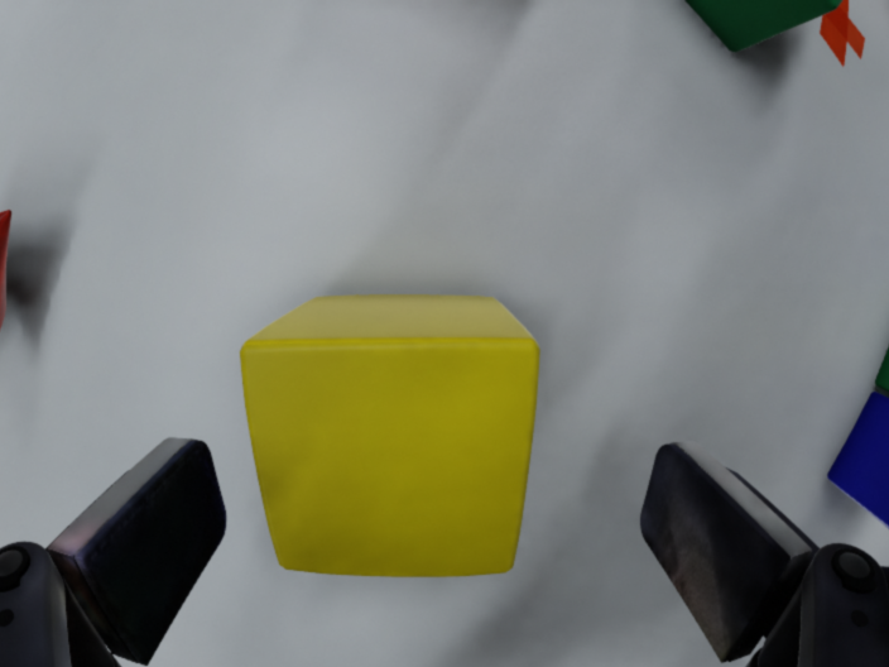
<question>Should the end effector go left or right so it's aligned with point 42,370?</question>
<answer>Left.</answer>
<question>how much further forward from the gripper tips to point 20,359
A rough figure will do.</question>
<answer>Approx. 3 centimeters.</answer>
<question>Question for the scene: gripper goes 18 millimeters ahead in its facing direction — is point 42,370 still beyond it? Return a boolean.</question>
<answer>True</answer>
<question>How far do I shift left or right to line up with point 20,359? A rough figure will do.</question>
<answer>Left 16 centimeters.</answer>
